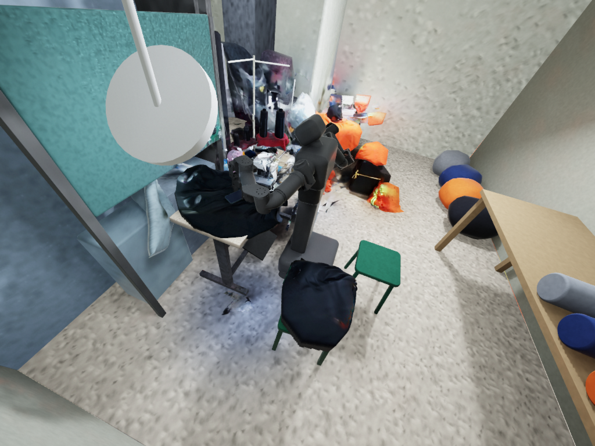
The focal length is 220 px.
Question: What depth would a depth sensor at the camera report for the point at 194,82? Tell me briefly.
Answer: The point at 194,82 has a depth from the camera of 434 millimetres.

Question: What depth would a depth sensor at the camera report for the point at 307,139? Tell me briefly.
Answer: The point at 307,139 has a depth from the camera of 1221 millimetres.

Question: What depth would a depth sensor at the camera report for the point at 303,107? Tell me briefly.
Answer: The point at 303,107 has a depth from the camera of 2614 millimetres.

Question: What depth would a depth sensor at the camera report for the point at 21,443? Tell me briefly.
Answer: The point at 21,443 has a depth from the camera of 616 millimetres.

